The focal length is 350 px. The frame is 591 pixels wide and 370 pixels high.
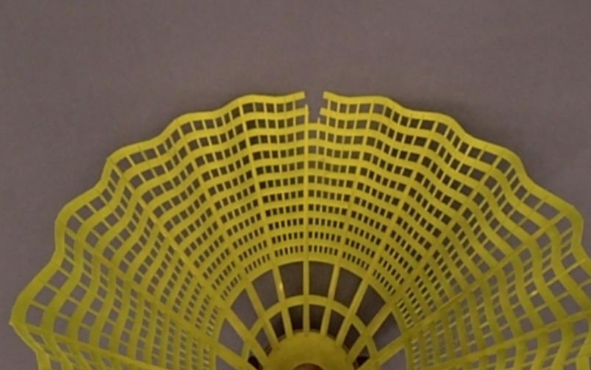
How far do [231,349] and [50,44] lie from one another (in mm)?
84

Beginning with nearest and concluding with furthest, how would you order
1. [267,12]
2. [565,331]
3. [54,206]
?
[565,331]
[267,12]
[54,206]

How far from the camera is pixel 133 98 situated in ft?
0.221

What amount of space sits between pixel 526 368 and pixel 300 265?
0.221 feet

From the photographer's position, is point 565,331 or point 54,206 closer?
point 565,331

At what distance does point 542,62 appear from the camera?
0.190 ft

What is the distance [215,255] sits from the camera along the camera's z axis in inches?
2.61

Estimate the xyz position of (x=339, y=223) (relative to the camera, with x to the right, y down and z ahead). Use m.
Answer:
(0.009, 0.008, 0.073)

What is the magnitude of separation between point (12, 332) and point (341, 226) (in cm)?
10.1

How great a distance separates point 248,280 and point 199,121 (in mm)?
33

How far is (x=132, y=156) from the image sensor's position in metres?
0.073

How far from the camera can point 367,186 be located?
7.2 centimetres

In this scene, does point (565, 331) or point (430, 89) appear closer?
point (565, 331)

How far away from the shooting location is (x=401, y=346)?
6.5cm

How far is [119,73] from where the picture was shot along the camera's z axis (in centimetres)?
6.5

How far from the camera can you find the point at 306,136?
67 mm

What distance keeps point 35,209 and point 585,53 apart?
11.5 cm

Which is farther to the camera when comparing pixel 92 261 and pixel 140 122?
pixel 140 122

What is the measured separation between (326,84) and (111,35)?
0.040 m

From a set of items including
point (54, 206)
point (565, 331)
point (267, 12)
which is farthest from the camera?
point (54, 206)

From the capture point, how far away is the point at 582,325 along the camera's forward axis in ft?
0.279

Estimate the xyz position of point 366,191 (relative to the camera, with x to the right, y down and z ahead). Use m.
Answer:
(0.015, 0.001, 0.073)

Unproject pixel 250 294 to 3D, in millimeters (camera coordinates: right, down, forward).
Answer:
(-9, 22, 73)
